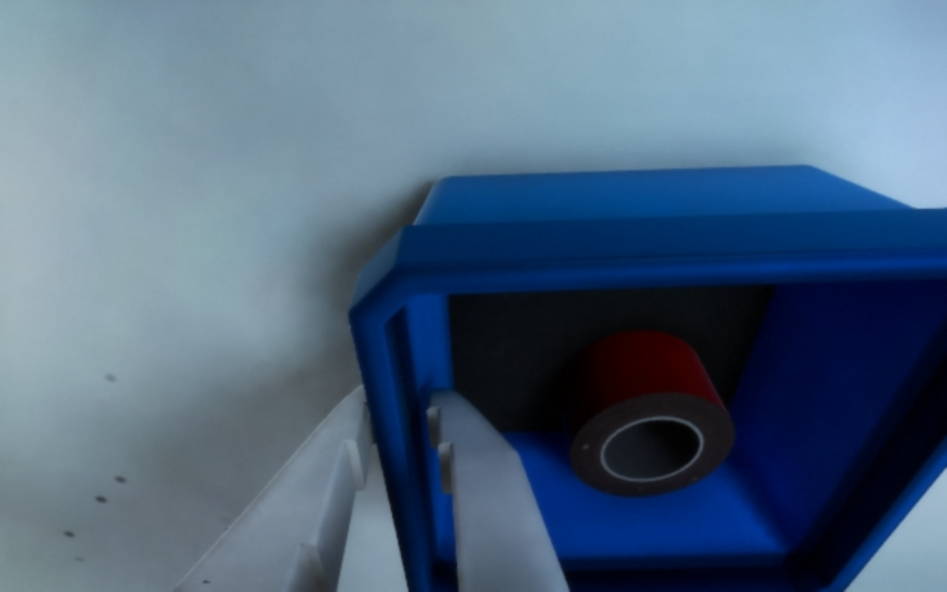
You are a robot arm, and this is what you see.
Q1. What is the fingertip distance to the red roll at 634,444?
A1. 0.075 m

